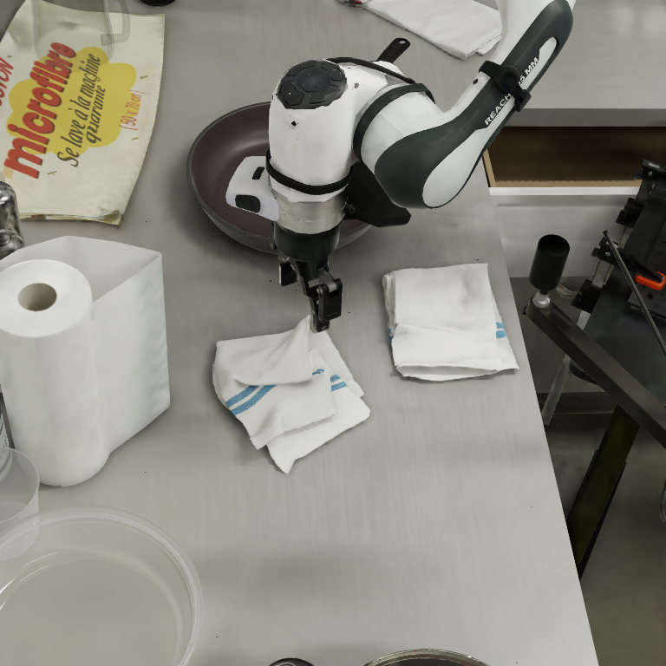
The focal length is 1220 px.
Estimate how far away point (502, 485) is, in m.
1.519
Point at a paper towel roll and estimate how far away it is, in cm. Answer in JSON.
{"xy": [89, 375], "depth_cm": 135.9}
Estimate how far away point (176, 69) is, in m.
2.012
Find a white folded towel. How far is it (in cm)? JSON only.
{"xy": [431, 329], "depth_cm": 164.5}
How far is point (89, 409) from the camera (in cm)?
139.6
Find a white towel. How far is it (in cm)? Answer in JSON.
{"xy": [275, 404], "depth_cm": 154.5}
